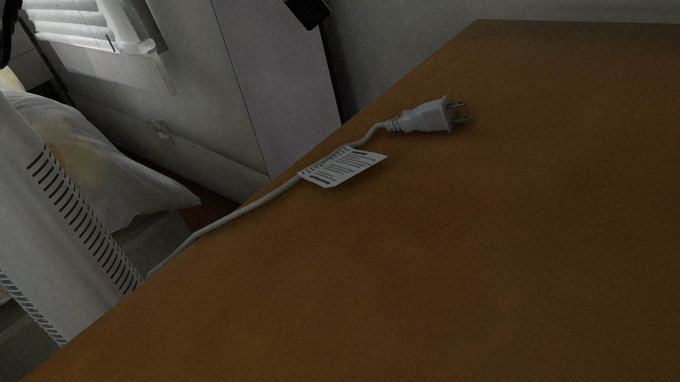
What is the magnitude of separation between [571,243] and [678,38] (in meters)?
0.251

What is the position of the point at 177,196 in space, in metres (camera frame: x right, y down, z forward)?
(-0.334, 0.011, 1.097)

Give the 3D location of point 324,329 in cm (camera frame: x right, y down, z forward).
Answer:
(-0.9, 7.8, 29.8)

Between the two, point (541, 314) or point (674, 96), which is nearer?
point (541, 314)

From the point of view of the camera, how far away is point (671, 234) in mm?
279

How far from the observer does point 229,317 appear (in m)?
0.329

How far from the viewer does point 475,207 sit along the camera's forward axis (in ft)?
1.120

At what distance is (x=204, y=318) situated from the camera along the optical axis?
334 mm

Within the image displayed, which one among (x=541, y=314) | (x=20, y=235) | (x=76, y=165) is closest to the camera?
(x=541, y=314)

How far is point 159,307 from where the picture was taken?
0.356 m

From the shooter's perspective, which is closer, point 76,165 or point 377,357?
point 377,357

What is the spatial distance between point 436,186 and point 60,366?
273mm

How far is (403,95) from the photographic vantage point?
0.494 m

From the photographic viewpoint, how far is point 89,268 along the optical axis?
2.216 feet

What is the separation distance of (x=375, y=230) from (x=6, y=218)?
46.8 cm

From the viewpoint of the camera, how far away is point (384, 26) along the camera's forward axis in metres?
0.870

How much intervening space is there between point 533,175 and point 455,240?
75mm

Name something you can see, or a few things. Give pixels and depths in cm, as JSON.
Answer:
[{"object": "white cord label", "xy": [347, 161], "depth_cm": 41.1}, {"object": "white plug", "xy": [434, 119], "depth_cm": 41.6}]
